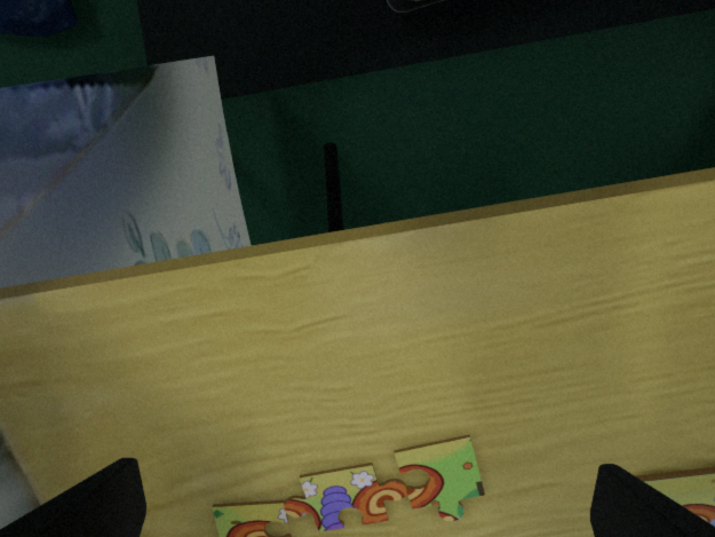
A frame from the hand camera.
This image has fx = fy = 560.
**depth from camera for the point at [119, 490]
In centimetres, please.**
10.1

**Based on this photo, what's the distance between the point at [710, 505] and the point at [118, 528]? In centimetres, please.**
33.5

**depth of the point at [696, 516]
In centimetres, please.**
8.4

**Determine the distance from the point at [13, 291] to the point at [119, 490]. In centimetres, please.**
22.9

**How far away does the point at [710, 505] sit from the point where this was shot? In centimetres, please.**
31.5

